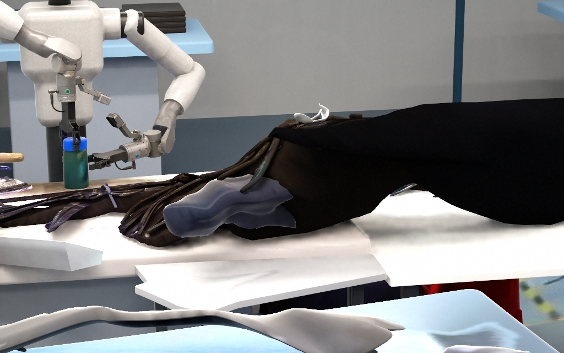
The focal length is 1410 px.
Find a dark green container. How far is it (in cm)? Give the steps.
Position in the image: (72, 173)
Opposite edges: (62, 170), (88, 168)
Size in pixels = sqrt((88 - 62)**2 + (170 - 168)**2) = 26 px
Actual size ~ 7.7 cm
Depth = focal length * actual size / size in pixels = 1410 * 7.7 / 26 = 417.6 cm
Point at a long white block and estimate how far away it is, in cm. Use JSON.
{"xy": [64, 251], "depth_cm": 351.9}
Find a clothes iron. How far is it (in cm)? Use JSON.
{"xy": [10, 188], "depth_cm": 427.6}
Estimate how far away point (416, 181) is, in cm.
392.6
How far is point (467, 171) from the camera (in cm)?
378.8
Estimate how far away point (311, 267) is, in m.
3.675
